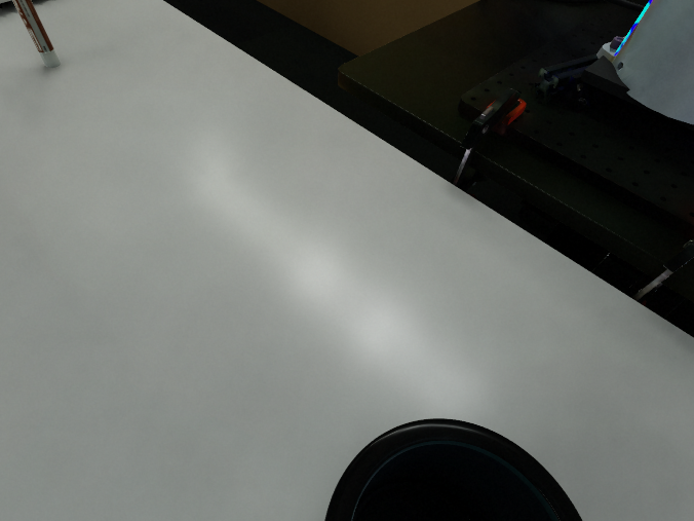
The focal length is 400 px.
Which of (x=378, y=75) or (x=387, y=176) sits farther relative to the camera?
(x=378, y=75)

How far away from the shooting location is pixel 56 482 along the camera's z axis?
0.216 metres

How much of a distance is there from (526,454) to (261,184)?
315mm

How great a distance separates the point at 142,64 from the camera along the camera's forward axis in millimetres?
508

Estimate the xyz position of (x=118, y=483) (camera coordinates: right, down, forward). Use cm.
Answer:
(-13.5, 13.2, 21.9)

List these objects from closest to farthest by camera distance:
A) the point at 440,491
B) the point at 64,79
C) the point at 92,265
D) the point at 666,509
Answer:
1. the point at 440,491
2. the point at 666,509
3. the point at 92,265
4. the point at 64,79

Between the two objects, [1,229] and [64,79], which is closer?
[1,229]

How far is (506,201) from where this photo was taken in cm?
169.9

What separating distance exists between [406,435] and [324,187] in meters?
0.276

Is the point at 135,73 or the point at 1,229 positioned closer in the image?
the point at 1,229

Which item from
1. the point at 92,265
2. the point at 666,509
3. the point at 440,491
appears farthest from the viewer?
the point at 92,265

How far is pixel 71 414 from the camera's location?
0.241 meters

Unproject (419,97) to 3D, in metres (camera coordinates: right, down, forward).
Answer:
(0.079, -0.178, 0.480)

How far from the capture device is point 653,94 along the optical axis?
0.413 metres

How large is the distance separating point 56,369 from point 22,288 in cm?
8.2

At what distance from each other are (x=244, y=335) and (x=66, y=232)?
18.6 centimetres

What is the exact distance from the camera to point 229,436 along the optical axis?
9.54 inches

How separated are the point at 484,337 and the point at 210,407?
0.204 metres

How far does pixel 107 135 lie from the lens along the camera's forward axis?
1.373 feet

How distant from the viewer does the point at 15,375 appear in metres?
0.253

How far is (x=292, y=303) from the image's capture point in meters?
0.310

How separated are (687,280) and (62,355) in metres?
0.482

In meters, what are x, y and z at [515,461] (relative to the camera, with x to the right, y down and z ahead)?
(0.070, 0.084, 0.163)
